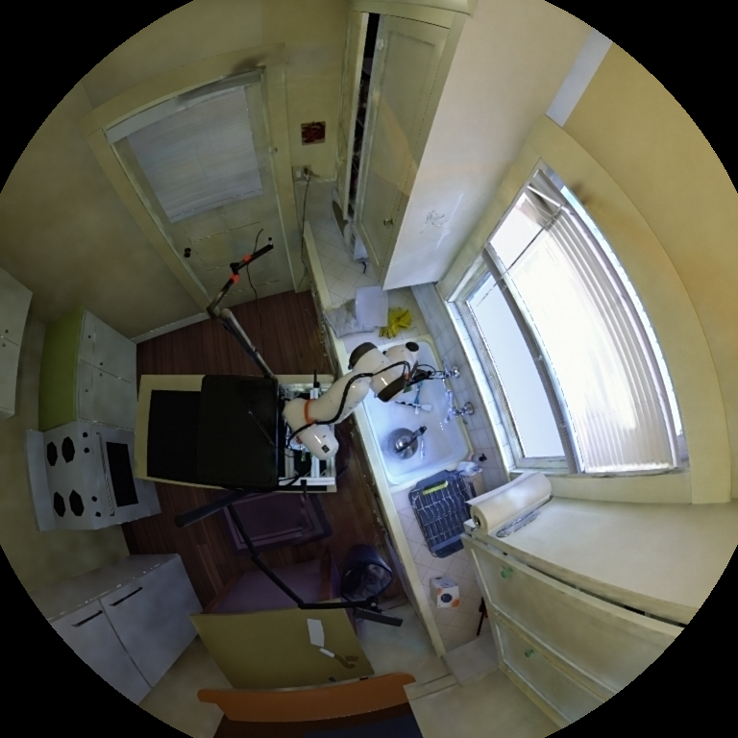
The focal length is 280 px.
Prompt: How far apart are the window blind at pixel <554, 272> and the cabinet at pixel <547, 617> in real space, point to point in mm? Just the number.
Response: 1010

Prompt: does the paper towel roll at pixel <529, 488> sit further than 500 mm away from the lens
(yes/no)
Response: Yes.

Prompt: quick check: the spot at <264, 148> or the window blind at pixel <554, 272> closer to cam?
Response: window blind at pixel <554, 272>

